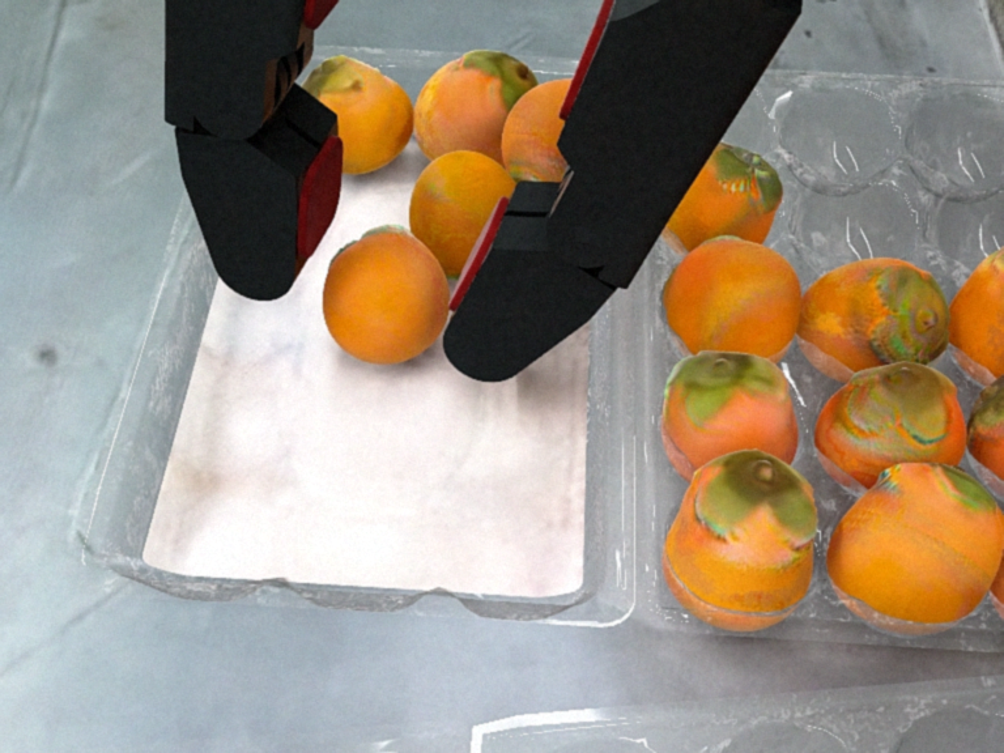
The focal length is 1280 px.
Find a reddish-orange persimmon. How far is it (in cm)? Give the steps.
Location: (877, 409)
Endpoints: (814, 444), (958, 404)
Apparent size = sqrt((958 - 814)^2 + (444 - 404)^2) = 149 px
Real size: about 4.2 cm
Depth = focal length * real size / apparent size = 1280 * 4.2 / 149 = 36.1 cm
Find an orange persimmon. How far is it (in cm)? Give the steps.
Location: (396, 271)
Endpoints: (347, 243), (420, 352)
Apparent size = sqrt((420 - 347)^2 + (352 - 243)^2) = 131 px
Real size: about 4.3 cm
Depth = focal length * real size / apparent size = 1280 * 4.3 / 131 = 42.0 cm
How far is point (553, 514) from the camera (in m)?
0.381
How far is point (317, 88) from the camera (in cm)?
45.1
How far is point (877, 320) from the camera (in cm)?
38.6
